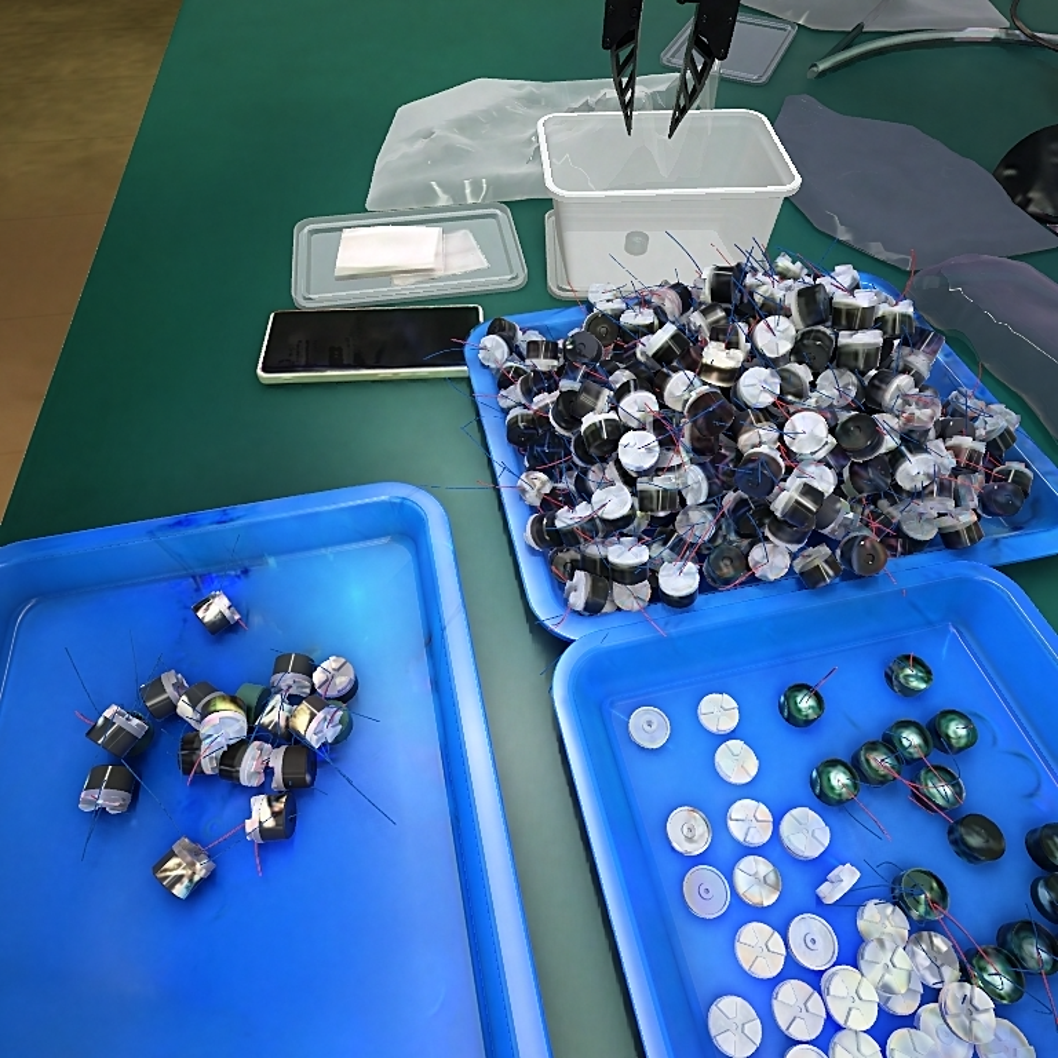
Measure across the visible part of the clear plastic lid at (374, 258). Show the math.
Actual size ≈ 19.2 cm
Edges: (292, 266), (520, 245)
Size in the image = √((520 − 292)² + (266 − 245)²) = 229 px
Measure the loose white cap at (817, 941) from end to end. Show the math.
Actual size ≈ 2.1 cm
Edges: (786, 941), (837, 941)
Size in the image = 837 − 786 = 51 px
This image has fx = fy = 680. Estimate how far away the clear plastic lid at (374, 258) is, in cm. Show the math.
Depth = focal length × actual size ÷ size in the image = 680 × 19.2 ÷ 229 = 57.0 cm
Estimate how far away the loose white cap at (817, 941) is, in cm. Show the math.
Depth = focal length × actual size ÷ size in the image = 680 × 2.1 ÷ 51 = 28.0 cm
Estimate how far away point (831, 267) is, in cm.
56.9
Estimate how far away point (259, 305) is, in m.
0.535
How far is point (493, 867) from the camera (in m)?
0.276
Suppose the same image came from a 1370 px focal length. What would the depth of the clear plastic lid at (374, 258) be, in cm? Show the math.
Depth = focal length × actual size ÷ size in the image = 1370 × 19.2 ÷ 229 = 114.9 cm
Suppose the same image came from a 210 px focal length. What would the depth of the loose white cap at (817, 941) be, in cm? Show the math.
Depth = focal length × actual size ÷ size in the image = 210 × 2.1 ÷ 51 = 8.6 cm
